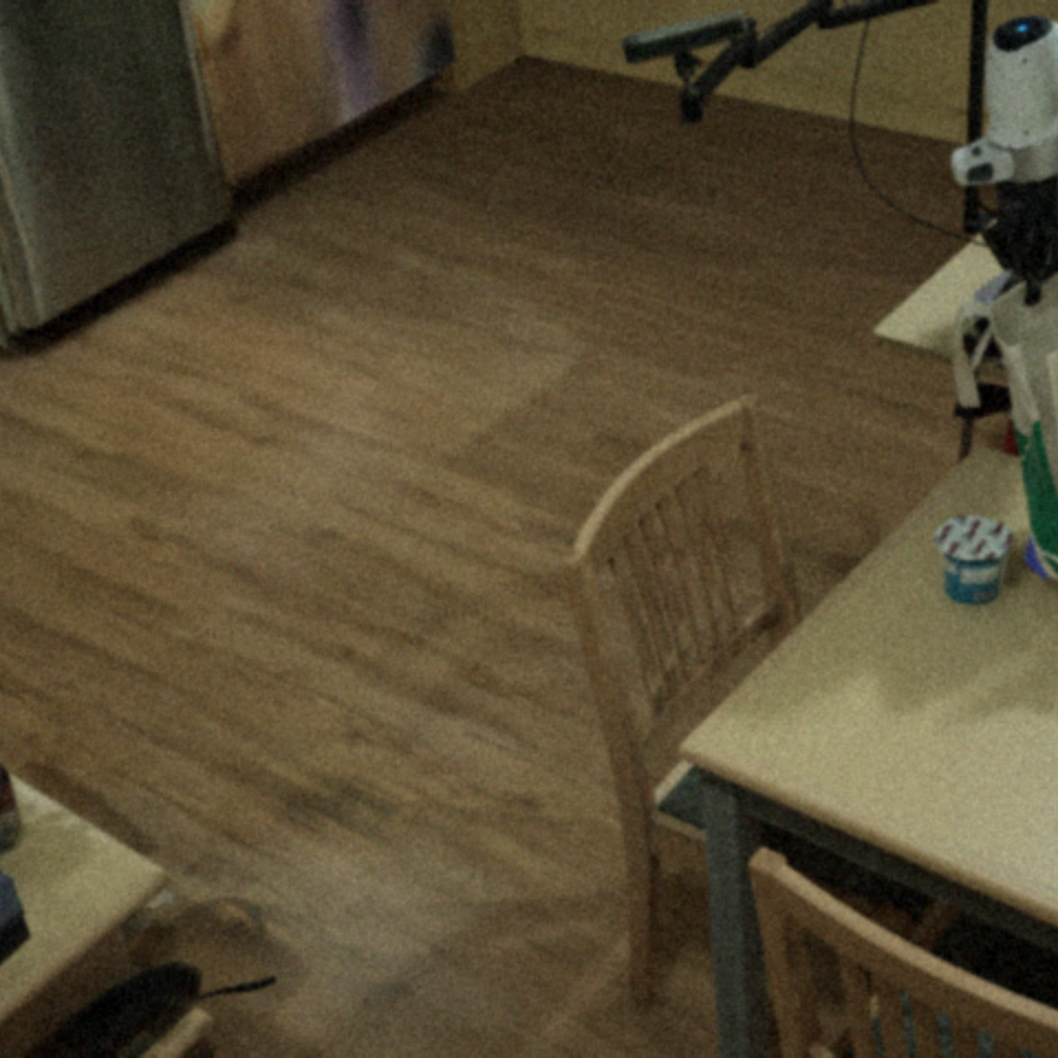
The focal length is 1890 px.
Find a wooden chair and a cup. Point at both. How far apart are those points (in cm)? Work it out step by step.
Wooden chair: at (646, 483), depth ≈ 262.2 cm
Cup: at (964, 556), depth ≈ 239.0 cm
Difference across the image ≈ 38.6 cm
Depth difference = 262.2 − 239.0 = 23.2 cm
Total distance = √(difference across the image² + depth difference²) = √(38.6² + 23.2²) = 45.0 cm
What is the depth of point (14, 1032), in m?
2.792
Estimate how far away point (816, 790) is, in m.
2.207
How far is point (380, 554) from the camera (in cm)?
402.9
